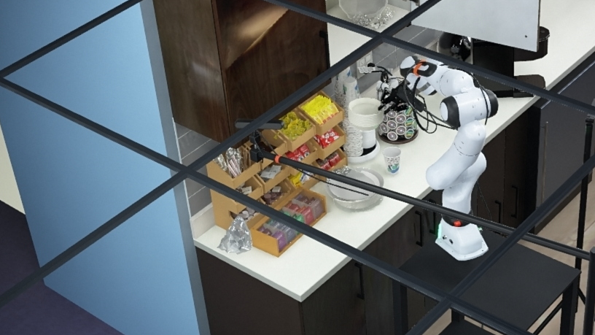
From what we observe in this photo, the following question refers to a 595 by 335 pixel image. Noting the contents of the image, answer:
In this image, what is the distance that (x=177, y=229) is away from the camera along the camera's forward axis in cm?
492.1

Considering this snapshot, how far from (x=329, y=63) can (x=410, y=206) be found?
0.812 meters

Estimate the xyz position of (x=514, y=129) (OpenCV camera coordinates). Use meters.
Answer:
(1.056, -0.185, 5.652)

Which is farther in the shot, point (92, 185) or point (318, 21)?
point (92, 185)

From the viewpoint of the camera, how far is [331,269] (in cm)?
475.5

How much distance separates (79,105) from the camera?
194.98 inches

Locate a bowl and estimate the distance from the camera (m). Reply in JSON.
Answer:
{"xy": [364, 111], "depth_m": 4.850}

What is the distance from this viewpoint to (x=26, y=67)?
200.61 inches

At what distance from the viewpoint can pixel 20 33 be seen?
4.981 m

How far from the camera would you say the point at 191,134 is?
4.748 meters

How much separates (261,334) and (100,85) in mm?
1264

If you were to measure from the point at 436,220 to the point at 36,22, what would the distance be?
6.449 ft

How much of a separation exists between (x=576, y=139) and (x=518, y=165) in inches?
18.86

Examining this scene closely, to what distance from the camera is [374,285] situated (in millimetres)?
5115

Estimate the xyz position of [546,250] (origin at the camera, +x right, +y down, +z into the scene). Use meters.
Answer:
(1.299, 0.434, 6.054)

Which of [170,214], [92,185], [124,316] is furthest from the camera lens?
[124,316]

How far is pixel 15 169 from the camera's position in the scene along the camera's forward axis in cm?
569.2
